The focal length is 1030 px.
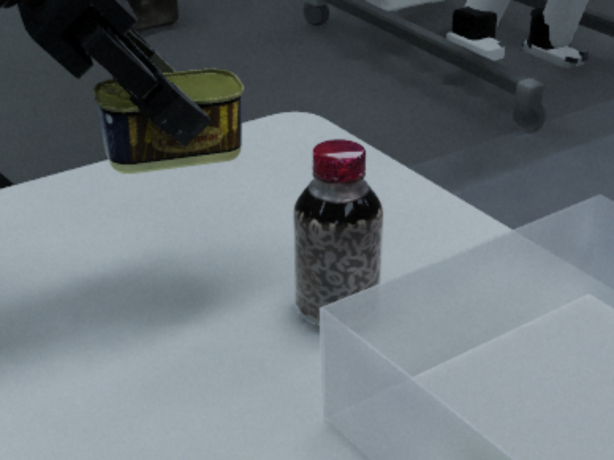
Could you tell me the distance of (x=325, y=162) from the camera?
718 mm

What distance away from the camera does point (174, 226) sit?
0.91m

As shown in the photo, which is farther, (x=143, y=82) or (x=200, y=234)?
(x=200, y=234)

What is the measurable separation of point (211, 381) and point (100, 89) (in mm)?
223

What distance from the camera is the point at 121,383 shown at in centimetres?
72.2

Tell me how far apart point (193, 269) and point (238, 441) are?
21.7 centimetres

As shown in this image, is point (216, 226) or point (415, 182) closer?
point (216, 226)

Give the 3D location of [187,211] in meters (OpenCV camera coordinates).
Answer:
(-0.107, -0.016, 0.936)

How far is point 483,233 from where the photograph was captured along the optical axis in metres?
0.90

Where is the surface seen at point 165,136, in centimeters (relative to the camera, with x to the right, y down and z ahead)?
(-9.9, -6.5, 73.8)

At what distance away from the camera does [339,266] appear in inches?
29.16

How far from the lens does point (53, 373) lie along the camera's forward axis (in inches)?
28.82

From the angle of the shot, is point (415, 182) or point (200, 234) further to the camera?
point (415, 182)

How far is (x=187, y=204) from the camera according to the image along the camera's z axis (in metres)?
0.95

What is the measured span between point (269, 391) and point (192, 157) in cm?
17.8

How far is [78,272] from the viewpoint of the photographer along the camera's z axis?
84.8 centimetres

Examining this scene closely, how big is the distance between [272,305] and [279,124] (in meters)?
0.34
